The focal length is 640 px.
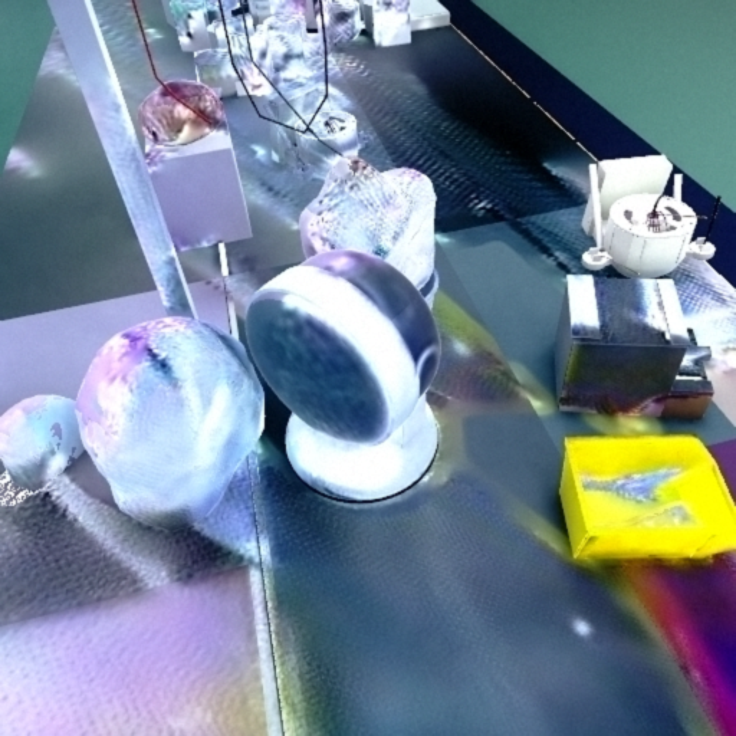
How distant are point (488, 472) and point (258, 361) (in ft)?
0.995

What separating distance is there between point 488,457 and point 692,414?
0.858ft

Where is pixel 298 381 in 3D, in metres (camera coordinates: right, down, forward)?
(-0.073, 0.014, 0.669)

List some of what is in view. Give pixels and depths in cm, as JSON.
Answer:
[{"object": "metallic block", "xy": [621, 334], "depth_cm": 74.3}, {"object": "yellow parts bin", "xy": [634, 463], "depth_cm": 70.8}]

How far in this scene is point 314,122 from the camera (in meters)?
1.262

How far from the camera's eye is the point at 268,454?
811 millimetres

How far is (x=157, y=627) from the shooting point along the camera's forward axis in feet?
2.166

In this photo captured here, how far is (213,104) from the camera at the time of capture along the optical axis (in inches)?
41.04

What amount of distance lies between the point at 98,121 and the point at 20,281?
62.2 centimetres

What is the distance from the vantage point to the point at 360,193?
0.741m

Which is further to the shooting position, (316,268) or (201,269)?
(201,269)

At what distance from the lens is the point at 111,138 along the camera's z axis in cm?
62.7

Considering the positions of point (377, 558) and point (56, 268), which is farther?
point (56, 268)

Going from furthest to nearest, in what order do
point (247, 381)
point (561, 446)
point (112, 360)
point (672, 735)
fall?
point (561, 446) → point (247, 381) → point (112, 360) → point (672, 735)

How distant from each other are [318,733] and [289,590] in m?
0.144

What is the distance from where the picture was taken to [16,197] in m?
1.336

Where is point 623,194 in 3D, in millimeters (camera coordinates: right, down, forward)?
(407, -276, 1021)

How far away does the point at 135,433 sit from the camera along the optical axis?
0.647m
